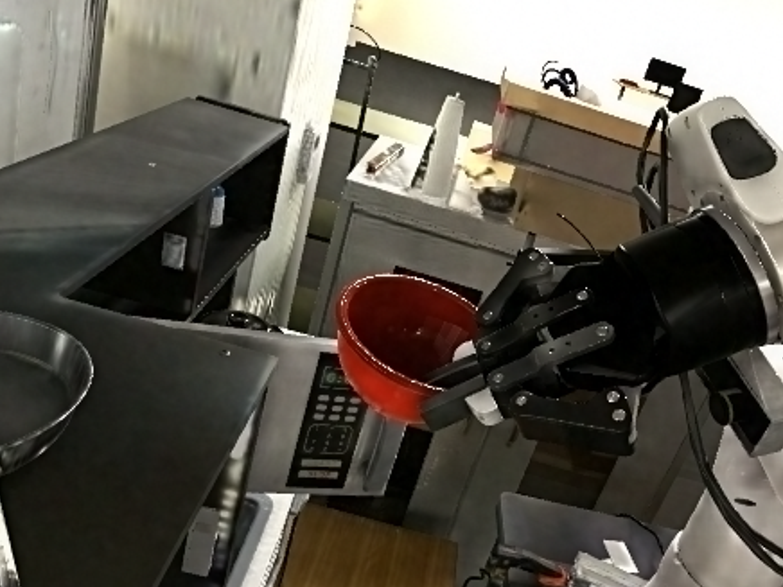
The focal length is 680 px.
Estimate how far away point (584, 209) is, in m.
1.38
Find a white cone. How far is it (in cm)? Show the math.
Pixel: (446, 142)
Opposite edges: (426, 195), (463, 102)
Span in pixels = √((463 - 426)² + (195 - 102)²) = 100 px
Actual span ≈ 20.3 cm
Distance from the camera = focal length · actual span / span in pixels = 680 · 20.3 / 100 = 138.0 cm
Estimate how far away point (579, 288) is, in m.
0.37
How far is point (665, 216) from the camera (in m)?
0.37
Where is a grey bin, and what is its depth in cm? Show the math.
Pixel: (586, 166)
Opposite edges: (560, 180), (576, 127)
Span in pixels = √((576 - 560)² + (180 - 127)²) = 55 px
Actual span ≈ 10.7 cm
Distance from the camera = focal length · actual span / span in pixels = 680 · 10.7 / 55 = 132.3 cm
